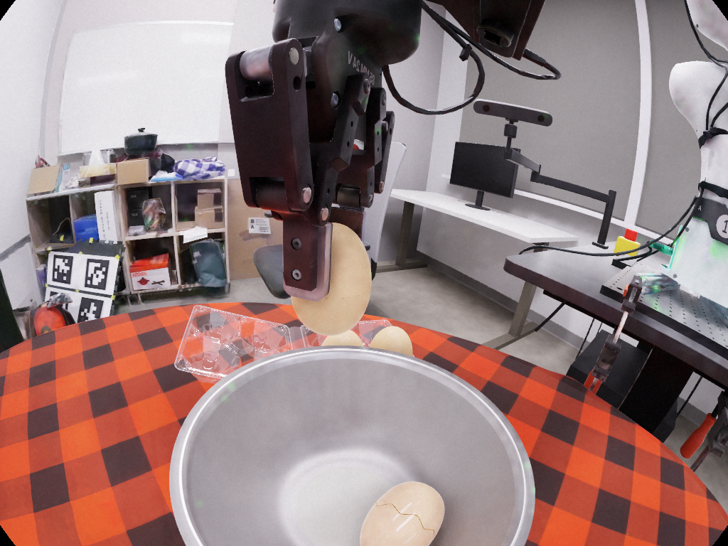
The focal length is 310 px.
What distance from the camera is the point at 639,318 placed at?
26.8 cm

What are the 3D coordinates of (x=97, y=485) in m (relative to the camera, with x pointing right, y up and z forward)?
(-0.198, -0.158, 0.123)

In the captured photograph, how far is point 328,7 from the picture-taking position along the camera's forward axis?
3.42 inches

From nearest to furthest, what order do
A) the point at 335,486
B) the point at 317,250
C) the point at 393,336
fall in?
the point at 317,250 → the point at 335,486 → the point at 393,336

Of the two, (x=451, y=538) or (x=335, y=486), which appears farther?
(x=335, y=486)

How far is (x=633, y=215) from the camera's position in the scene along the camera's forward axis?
1283 millimetres

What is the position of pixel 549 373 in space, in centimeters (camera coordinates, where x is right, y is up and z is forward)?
(23.7, -12.9, 32.6)

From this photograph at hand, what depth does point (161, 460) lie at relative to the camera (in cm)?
16.9

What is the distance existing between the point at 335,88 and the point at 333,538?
246 millimetres

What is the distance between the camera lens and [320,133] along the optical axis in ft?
0.389

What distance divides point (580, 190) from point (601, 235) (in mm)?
157

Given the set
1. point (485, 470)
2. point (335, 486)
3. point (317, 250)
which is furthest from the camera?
point (335, 486)

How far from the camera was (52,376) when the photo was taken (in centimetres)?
19.5

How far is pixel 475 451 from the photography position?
0.170 meters

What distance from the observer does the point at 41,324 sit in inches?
33.15

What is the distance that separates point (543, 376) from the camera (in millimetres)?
321

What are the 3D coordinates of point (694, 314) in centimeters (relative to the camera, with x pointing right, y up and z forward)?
(50.1, -6.3, 26.3)

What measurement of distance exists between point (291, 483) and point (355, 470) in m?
0.049

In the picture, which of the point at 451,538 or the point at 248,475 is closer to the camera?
the point at 451,538

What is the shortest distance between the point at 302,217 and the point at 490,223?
1568 mm

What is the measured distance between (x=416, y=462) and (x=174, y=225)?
1924 millimetres

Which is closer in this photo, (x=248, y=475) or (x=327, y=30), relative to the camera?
(x=327, y=30)

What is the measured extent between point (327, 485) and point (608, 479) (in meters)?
0.255
